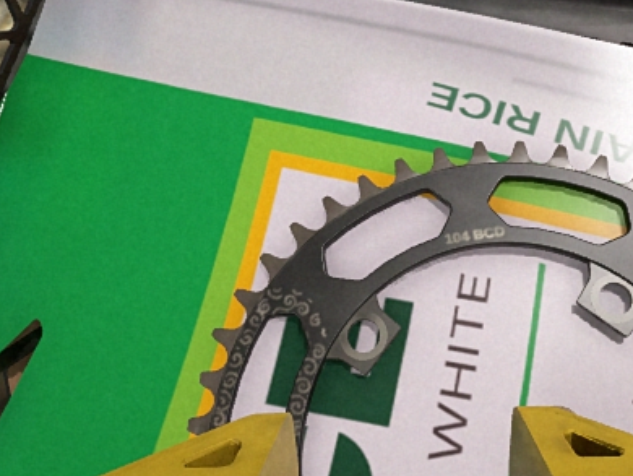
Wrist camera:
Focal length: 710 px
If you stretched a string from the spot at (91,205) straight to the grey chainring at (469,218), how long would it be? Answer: Around 4.5 in.
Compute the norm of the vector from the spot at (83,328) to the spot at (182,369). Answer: About 1.2 in apart.
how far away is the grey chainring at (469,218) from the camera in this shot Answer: The grey chainring at (469,218) sits about 7.9 in away.
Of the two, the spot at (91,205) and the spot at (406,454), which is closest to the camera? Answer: the spot at (406,454)
